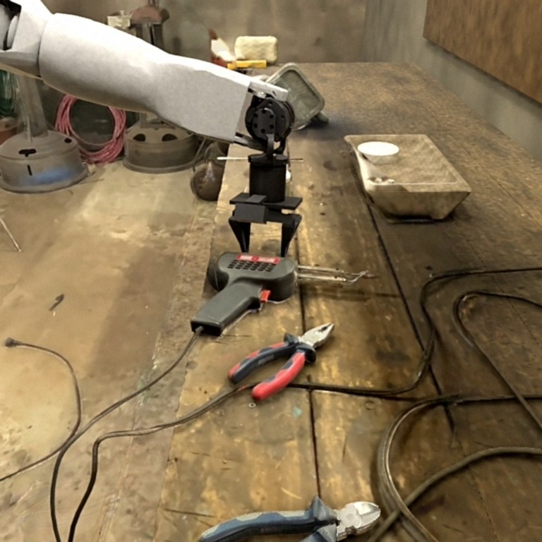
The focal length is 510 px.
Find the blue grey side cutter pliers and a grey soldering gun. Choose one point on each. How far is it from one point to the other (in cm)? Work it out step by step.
Blue grey side cutter pliers: at (289, 524), depth ≈ 44.6 cm
Grey soldering gun: at (237, 293), depth ≈ 72.6 cm
Difference in the image plane ≈ 19.8 cm
Depth difference = 72.6 - 44.6 = 28.0 cm
Straight-line distance = √(difference in the image plane² + depth difference²) = √(19.8² + 28.0²) = 34.3 cm
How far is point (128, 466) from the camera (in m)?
1.55
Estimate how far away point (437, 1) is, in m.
1.98
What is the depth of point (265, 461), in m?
0.52
